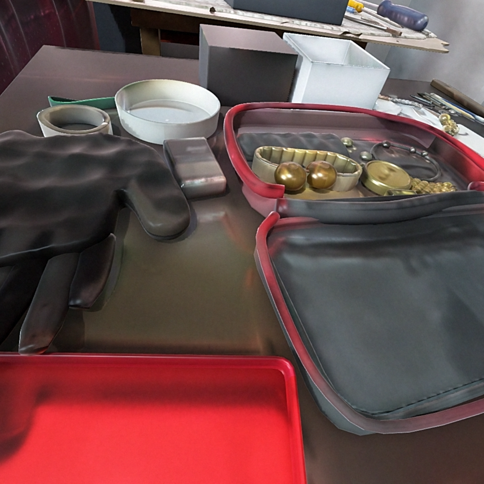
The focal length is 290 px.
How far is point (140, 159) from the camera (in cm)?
20.7
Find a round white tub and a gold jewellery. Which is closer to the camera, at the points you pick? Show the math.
Round white tub: at (146, 108), depth ≈ 29.4 cm
Gold jewellery: at (282, 171), depth ≈ 21.5 cm
Compare the depths: 21.5 < 29.4
Closer to the camera: gold jewellery
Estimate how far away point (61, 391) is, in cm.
12.1
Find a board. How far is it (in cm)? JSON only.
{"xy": [427, 42], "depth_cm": 46.2}
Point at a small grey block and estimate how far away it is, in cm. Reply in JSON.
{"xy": [200, 167], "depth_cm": 21.5}
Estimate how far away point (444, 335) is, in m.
0.15
